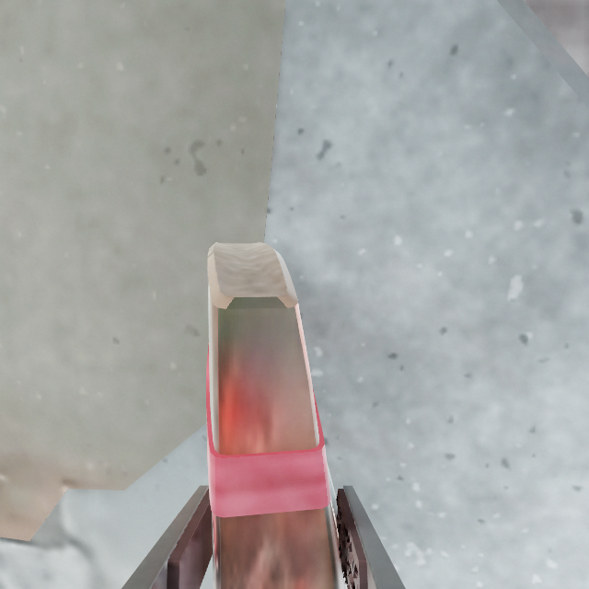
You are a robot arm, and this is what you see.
1. Quick one: depth of the cricket bat located at column 282, row 465? Report lengths in inches.
Around 4.6 inches.
2. Work out how far the surface at column 284, row 405 is from the camera's viewpoint. Report lengths in inches.
Somewhere near 4.5 inches.
3. What's the depth of the surface at column 241, row 579 in this frame? Report lengths in inches.
The surface at column 241, row 579 sits about 4.8 inches away.
4. Distance between the cricket bat located at column 282, row 465 and the surface at column 225, row 504 please
Report lengths in inches.
That's roughly 0.7 inches.
5. Tell me the distance between the camera and the surface at column 225, row 504. Report lengths in inches.
4.6 inches or so.
6. Say the depth of the surface at column 325, row 457. Report lengths in inches.
4.7 inches or so.
7. Quick one: depth of the surface at column 226, row 282? Report lengths in inches.
Maybe 4.8 inches.
8. How far is the surface at column 262, row 389 from where the picture was taken? Report lengths in inches.
The depth is 4.4 inches.
